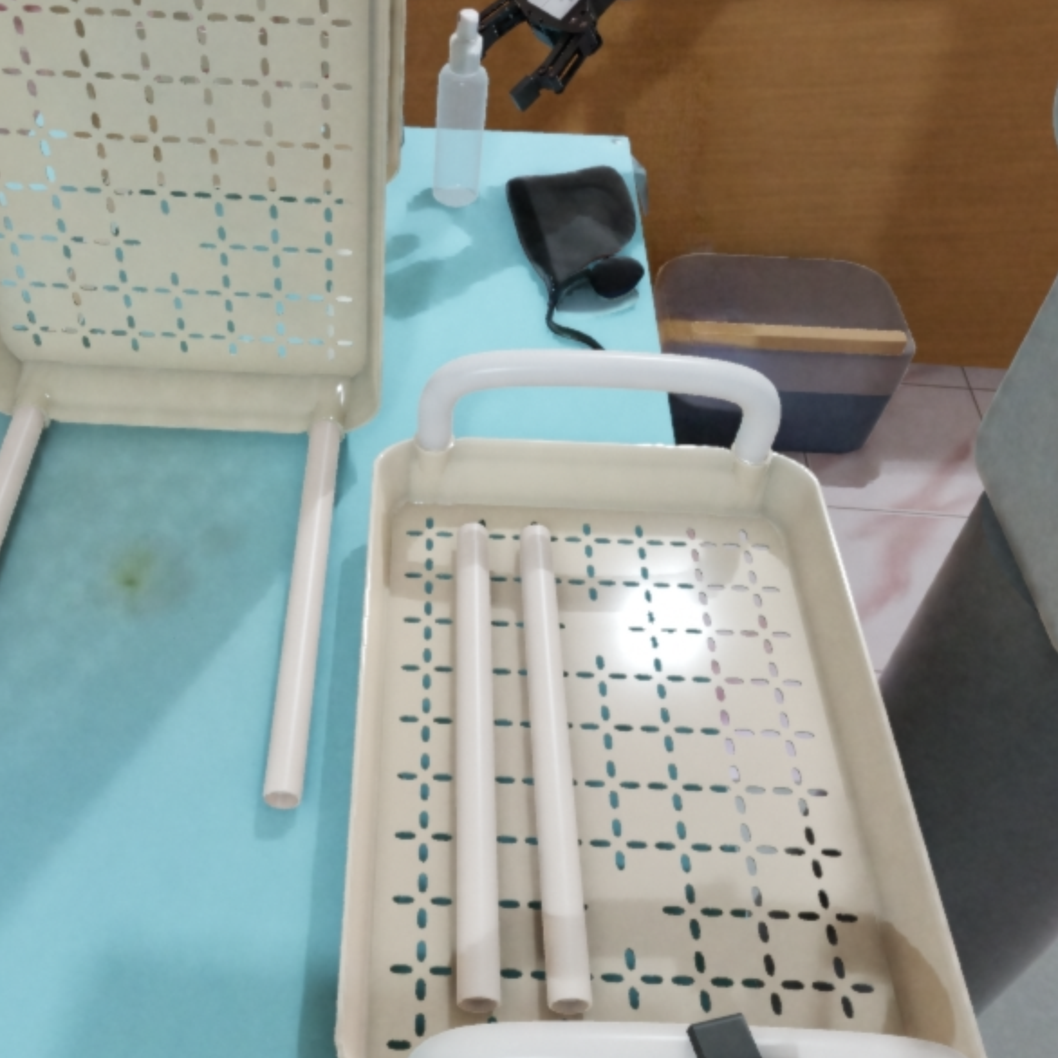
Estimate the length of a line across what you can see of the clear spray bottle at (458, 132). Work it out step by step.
True span ≈ 10.5 cm
Opposite edges: (453, 207), (463, 74)
Span in the image = √((463 - 453)² + (207 - 74)²) = 133 px
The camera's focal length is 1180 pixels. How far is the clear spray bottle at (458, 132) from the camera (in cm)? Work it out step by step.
Depth = focal length × true span / span in the image = 1180 × 10.5 / 133 = 93.2 cm
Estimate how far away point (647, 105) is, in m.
1.71
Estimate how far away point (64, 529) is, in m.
0.70
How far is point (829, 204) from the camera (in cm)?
179.8
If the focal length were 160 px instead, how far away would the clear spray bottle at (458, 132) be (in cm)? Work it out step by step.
Depth = focal length × true span / span in the image = 160 × 10.5 / 133 = 12.6 cm
